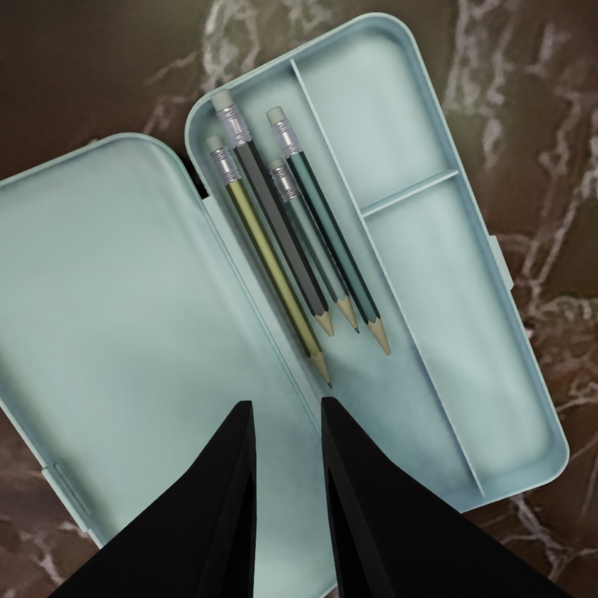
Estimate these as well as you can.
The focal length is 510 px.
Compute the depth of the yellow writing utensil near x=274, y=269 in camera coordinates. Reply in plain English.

Depth: 0.209 metres.

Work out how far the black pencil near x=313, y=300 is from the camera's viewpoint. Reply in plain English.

0.210 metres or so.

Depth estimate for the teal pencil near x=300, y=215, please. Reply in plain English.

The depth is 0.202 metres.

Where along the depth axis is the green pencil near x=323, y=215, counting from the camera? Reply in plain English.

Somewhere near 0.202 metres.

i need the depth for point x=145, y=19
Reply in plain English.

0.194 metres from the camera.

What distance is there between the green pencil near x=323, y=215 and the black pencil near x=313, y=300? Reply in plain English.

They're about 0.034 metres apart.

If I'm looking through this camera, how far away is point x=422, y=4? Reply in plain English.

0.188 metres from the camera.

